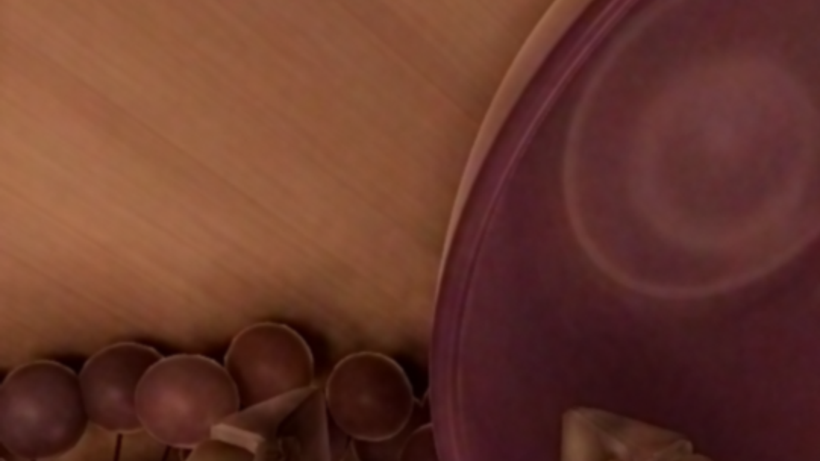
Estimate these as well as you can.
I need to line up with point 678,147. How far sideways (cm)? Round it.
4 centimeters to the right
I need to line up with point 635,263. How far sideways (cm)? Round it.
4 centimeters to the right
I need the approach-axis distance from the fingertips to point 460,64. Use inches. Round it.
3 inches
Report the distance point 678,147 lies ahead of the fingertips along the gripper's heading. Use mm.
85 millimeters
